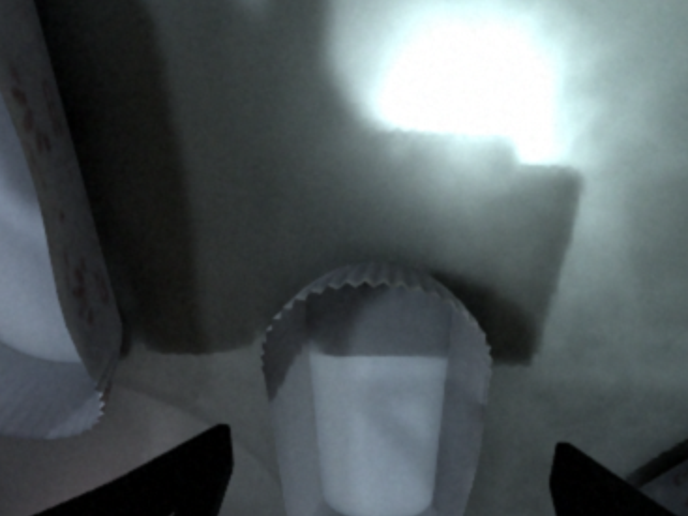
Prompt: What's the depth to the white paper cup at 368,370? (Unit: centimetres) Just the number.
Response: 15.0

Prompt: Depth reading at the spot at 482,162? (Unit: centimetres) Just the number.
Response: 11.2

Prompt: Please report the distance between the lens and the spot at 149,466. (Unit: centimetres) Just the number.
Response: 8.6

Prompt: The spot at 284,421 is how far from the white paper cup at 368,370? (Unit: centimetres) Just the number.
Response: 3.3

